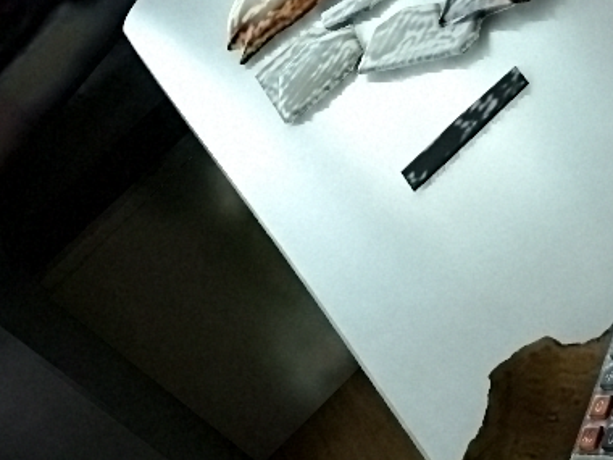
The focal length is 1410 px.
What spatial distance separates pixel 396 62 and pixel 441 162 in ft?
0.488

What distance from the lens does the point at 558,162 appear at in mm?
869

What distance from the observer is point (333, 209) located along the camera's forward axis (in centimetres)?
102.0

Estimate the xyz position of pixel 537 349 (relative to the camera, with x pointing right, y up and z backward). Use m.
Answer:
(0.116, -0.060, -0.695)

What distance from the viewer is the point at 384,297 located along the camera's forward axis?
0.903 m

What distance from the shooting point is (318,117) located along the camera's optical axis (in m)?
1.127

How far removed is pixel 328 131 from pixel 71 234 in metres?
0.959

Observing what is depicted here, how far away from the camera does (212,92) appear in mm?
1299

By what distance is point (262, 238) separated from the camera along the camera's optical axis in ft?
6.756

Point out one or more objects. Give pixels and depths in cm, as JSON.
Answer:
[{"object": "small dark bar", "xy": [475, 118], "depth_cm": 96.3}, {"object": "flat white streaked slab", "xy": [412, 46], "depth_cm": 107.9}]

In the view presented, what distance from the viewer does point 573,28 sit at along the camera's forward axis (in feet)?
3.139

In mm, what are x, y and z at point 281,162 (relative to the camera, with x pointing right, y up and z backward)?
(-19, 53, -1121)

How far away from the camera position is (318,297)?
95.7 centimetres
